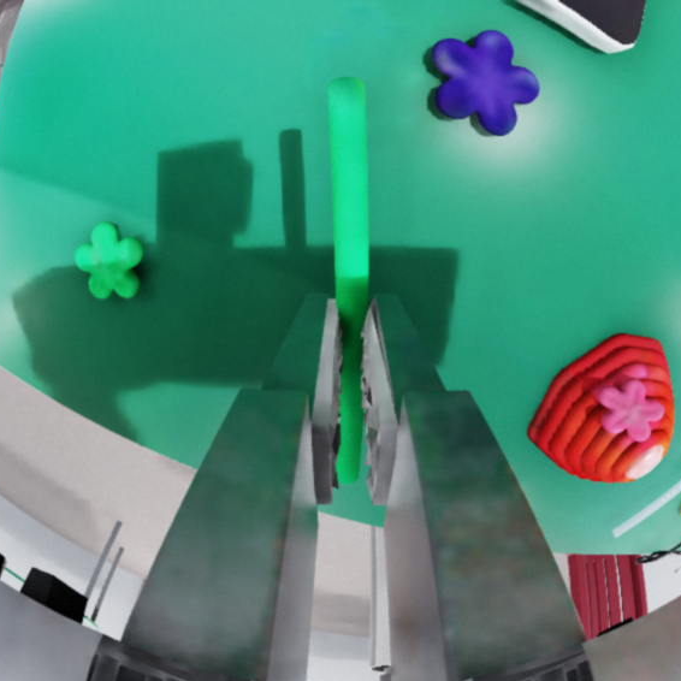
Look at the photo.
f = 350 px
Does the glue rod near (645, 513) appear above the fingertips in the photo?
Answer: Nope.
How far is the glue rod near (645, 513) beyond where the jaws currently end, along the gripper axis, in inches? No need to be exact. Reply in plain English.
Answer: For the fingertips to be even with the glue rod near (645, 513), the arm must advance 1 inch.
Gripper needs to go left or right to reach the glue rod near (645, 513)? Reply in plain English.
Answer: The glue rod near (645, 513) lies to the gripper's right.
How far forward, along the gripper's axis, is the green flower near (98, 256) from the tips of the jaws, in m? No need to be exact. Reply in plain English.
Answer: The remaining forward travel before the fingers are even with the green flower near (98, 256) is 0.04 metres.
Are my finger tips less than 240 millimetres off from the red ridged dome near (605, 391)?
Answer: Yep
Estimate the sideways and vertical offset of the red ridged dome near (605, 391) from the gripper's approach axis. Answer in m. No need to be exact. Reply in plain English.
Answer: To center the red ridged dome near (605, 391) on the tool axis, the gripper moves 0.10 metres to the right and 0.03 metres down.
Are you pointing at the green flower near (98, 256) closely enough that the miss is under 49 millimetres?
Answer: Nope
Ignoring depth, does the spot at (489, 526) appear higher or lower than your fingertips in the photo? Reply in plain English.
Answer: The spot at (489, 526) is lower in the photo.
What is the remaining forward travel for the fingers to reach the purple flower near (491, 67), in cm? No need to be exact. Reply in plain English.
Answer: In the pointing direction, the distance still to close between the jaws and the purple flower near (491, 67) is 3 centimetres.
